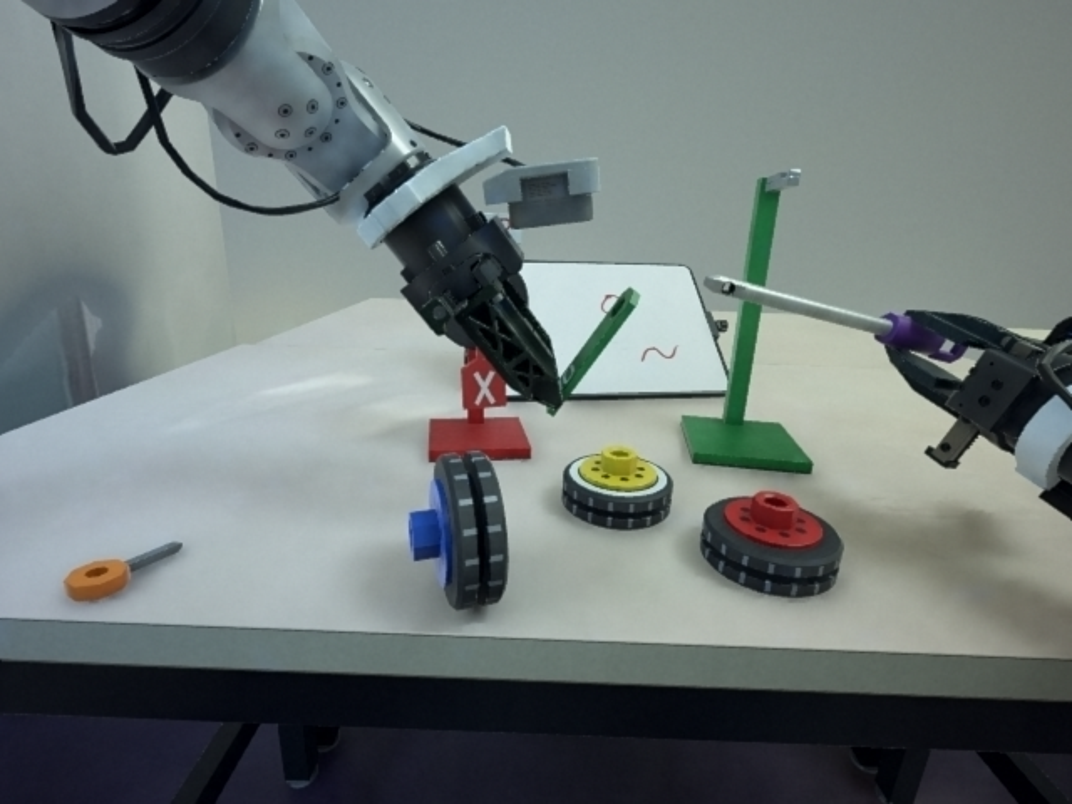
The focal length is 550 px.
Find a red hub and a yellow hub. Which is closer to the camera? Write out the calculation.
Red hub: at (757, 525), depth: about 29.5 cm
Yellow hub: at (605, 473), depth: about 35.1 cm
Compare the depths: 29.5 < 35.1
Closer to the camera: red hub
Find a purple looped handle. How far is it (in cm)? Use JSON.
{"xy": [890, 327], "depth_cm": 35.7}
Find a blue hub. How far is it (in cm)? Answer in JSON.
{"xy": [429, 543], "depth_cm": 24.4}
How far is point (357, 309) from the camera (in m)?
1.16
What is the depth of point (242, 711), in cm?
27.3
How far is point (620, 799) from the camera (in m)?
0.98
